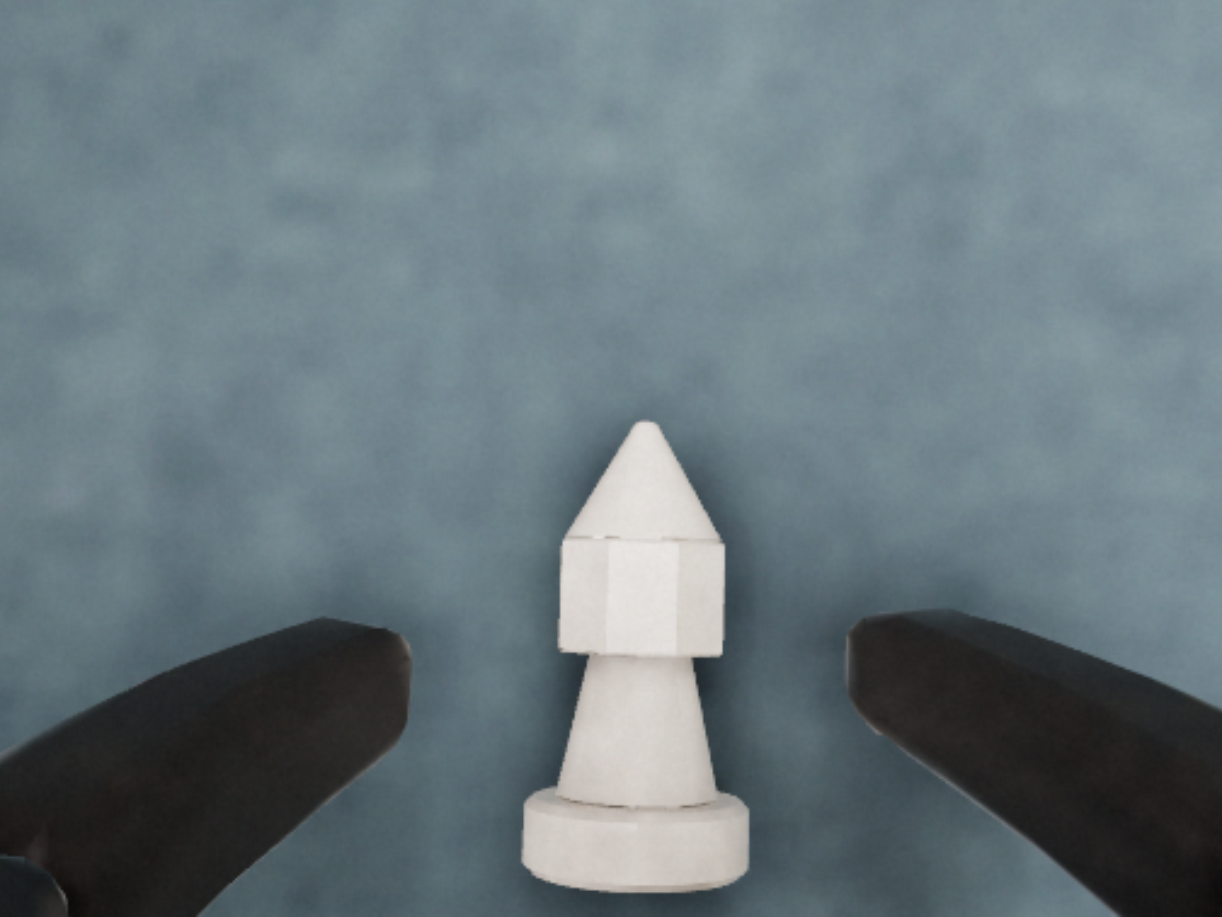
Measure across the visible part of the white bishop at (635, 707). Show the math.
Actual size ≈ 4.4 cm
Edge pixels: (635, 426), (635, 892)
Apparent size = 892 - 426 = 466 px
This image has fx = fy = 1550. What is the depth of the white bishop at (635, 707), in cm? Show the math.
Distance = focal length × actual size / apparent size = 1550 × 4.4 / 466 = 14.6 cm
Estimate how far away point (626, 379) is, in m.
0.17
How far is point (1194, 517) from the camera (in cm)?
16.5
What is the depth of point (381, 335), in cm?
16.6
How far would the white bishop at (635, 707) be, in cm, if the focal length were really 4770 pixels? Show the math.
Distance = focal length × actual size / apparent size = 4770 × 4.4 / 466 = 45.0 cm
